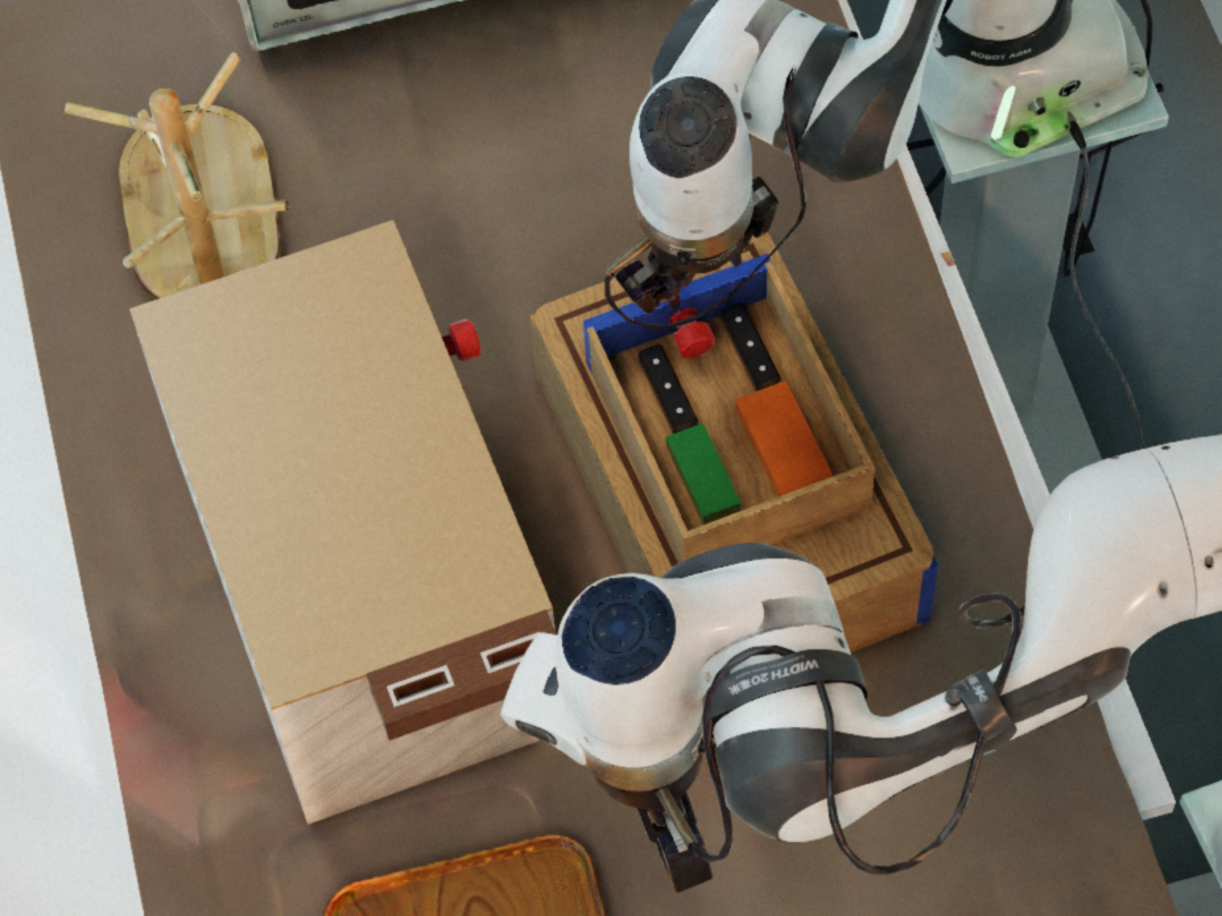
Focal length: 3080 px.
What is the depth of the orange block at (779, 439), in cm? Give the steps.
Physical size ~ 4.6 cm
Edge pixels: (756, 451), (807, 426)
Apparent size = sqrt((807 - 756)**2 + (451 - 426)**2) = 57 px
Depth = focal length * physical size / apparent size = 3080 * 4.6 / 57 = 248.6 cm
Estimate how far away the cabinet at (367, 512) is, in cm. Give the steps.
Physical size ~ 44.0 cm
Edge pixels: (281, 257), (454, 770)
Apparent size = sqrt((454 - 281)**2 + (770 - 257)**2) = 541 px
Depth = focal length * physical size / apparent size = 3080 * 44.0 / 541 = 250.5 cm
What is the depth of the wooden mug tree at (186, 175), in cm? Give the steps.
Physical size ~ 13.9 cm
Edge pixels: (121, 197), (266, 149)
Apparent size = sqrt((266 - 121)**2 + (197 - 149)**2) = 153 px
Depth = focal length * physical size / apparent size = 3080 * 13.9 / 153 = 279.8 cm
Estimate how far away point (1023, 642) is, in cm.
187.7
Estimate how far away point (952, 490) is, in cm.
264.3
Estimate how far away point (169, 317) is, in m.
2.481
